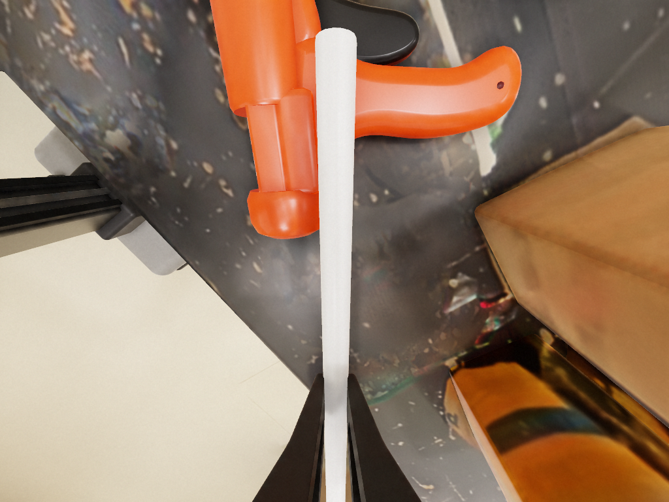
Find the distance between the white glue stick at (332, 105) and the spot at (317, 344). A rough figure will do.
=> approx 15 cm
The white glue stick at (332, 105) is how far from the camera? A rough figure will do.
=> I'd say 6 cm.
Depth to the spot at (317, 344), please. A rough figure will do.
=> Maybe 17 cm.
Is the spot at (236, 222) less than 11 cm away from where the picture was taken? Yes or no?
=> No.
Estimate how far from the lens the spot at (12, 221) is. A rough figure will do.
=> Approximately 39 cm.
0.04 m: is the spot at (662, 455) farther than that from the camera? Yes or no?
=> Yes.
